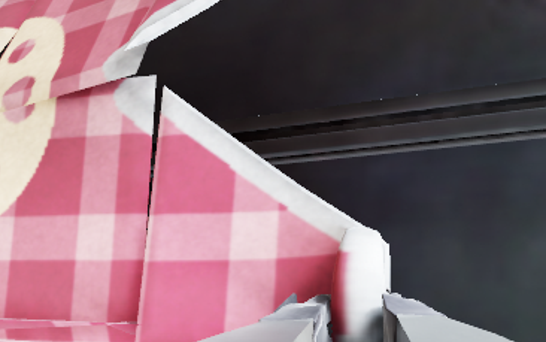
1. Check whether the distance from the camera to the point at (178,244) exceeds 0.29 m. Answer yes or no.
no
